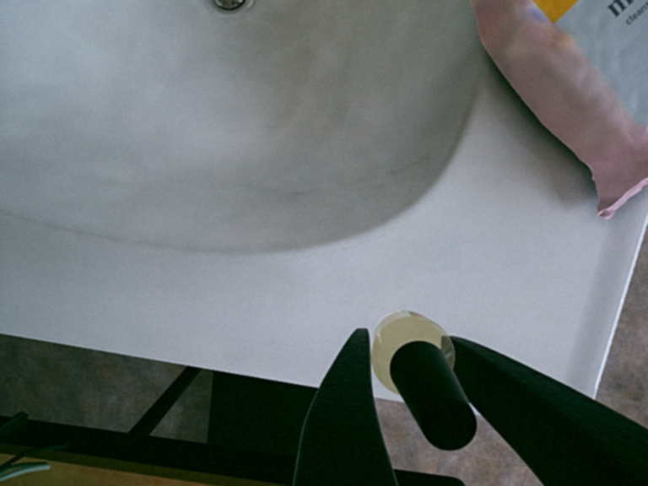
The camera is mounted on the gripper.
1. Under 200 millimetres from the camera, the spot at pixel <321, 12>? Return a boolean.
false
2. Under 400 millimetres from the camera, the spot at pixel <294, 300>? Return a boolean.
true
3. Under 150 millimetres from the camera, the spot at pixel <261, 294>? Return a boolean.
false
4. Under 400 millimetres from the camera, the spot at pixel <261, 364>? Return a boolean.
true
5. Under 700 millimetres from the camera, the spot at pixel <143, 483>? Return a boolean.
true
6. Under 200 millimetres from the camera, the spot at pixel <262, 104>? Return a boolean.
false
